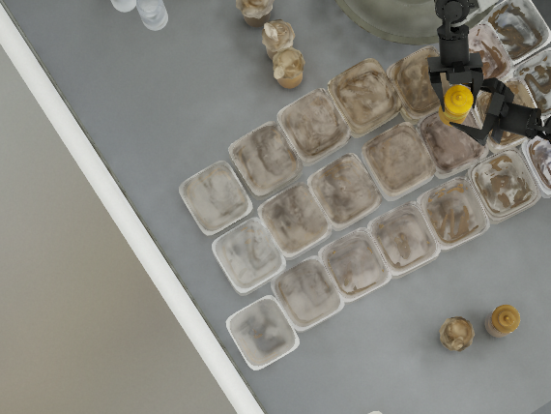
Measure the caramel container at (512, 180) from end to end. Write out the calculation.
Real span ≈ 12.6 cm
Opposite edges: (490, 155), (518, 211)
Span in the image = √((518 − 490)² + (211 − 155)²) = 63 px
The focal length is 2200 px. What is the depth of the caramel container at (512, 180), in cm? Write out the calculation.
Depth = focal length × real span ÷ span in the image = 2200 × 12.6 ÷ 63 = 440.0 cm
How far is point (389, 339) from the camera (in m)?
4.558
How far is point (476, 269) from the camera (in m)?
4.569
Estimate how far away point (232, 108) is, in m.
4.628
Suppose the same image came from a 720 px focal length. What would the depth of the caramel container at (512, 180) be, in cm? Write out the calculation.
Depth = focal length × real span ÷ span in the image = 720 × 12.6 ÷ 63 = 144.0 cm
